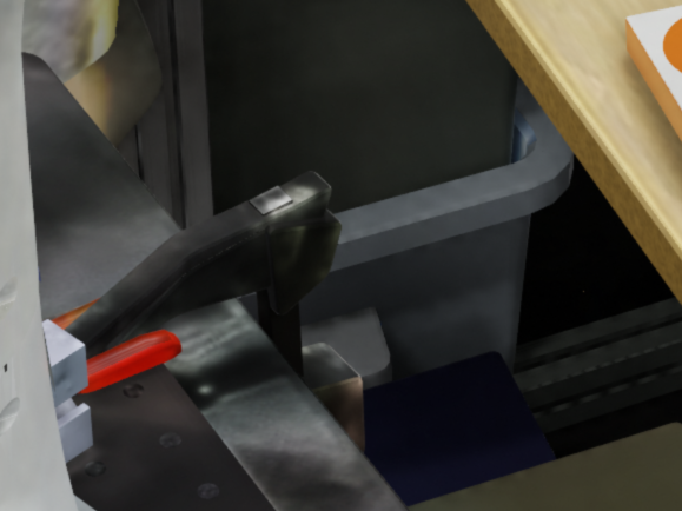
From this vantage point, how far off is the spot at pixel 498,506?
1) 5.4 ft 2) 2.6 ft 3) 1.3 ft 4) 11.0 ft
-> 1
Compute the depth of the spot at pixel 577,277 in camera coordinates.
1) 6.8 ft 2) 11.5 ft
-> 1
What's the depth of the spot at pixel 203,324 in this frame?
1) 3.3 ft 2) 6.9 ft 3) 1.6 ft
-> 1
